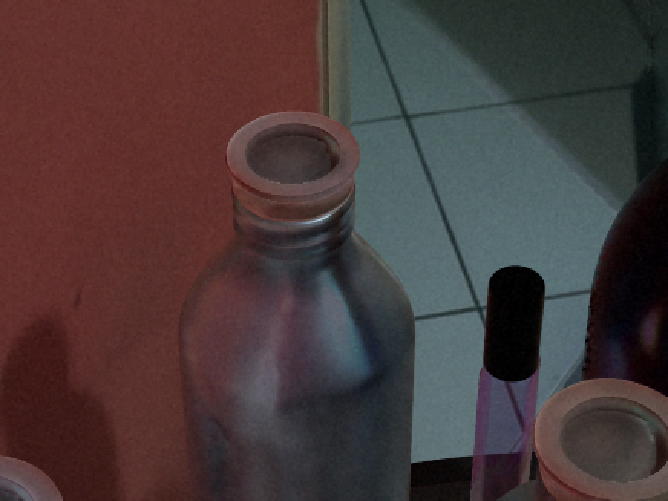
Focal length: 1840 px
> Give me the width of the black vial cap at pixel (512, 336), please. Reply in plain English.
The width of the black vial cap at pixel (512, 336) is 1.7 cm.
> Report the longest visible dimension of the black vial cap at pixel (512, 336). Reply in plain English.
The real-world length of the black vial cap at pixel (512, 336) comes to approximately 3.9 cm.
